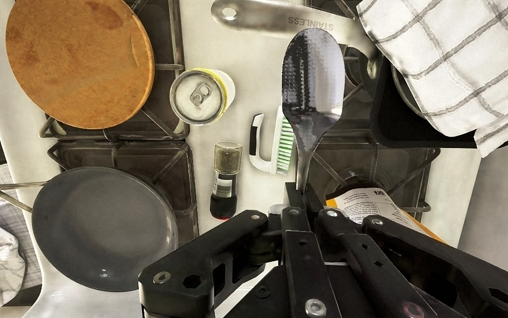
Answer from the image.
Looking down the gripper's axis, the fingertips are behind the pepper grinder at <219, 201> by 21.3 cm.
Looking down the gripper's axis, the fingertips are behind the brown round wooden board at <106, 68> by 20.4 cm.
Looking down the gripper's axis, the fingertips are behind the dark frying pan at <101, 236> by 21.6 cm.
With respect to the gripper tips, the lateral displacement of the dark frying pan at <101, 236> is 26.8 cm left.
The lateral offset of the brown round wooden board at <106, 68> from the gripper fingertips is 21.3 cm left.
